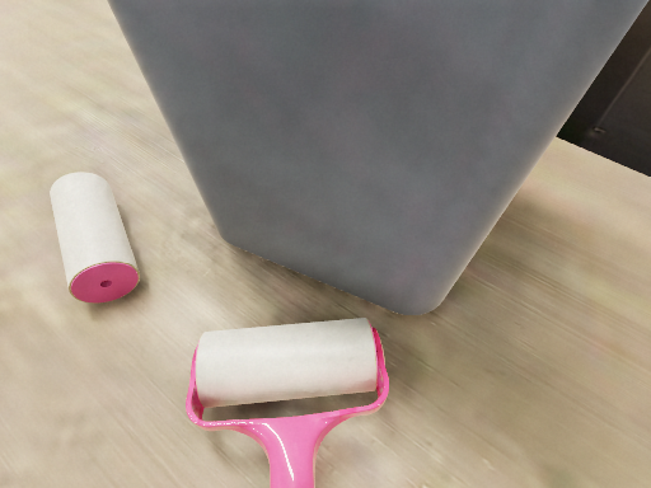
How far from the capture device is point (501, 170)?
0.149 meters

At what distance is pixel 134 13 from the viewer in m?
0.162

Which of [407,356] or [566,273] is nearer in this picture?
[407,356]

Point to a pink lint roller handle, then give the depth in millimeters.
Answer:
(293, 458), 179 millimeters

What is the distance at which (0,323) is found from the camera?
268 millimetres

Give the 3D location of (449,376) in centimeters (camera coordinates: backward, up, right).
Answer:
(-24.7, -8.5, 8.0)

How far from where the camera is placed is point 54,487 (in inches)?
8.26

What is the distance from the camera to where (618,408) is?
0.236 meters

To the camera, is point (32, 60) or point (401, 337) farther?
point (32, 60)

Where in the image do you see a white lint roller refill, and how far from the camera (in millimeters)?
[109, 261], 252 millimeters

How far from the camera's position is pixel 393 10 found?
115 mm

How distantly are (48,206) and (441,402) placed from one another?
352mm

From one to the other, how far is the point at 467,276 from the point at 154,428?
0.235 metres

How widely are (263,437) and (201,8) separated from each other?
0.189m

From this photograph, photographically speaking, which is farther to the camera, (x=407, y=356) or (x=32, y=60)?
(x=32, y=60)

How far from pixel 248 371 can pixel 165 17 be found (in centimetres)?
17.1

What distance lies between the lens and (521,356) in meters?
0.255

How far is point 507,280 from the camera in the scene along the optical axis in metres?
0.291

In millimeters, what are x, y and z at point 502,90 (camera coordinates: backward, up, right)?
(-120, 48, 55)
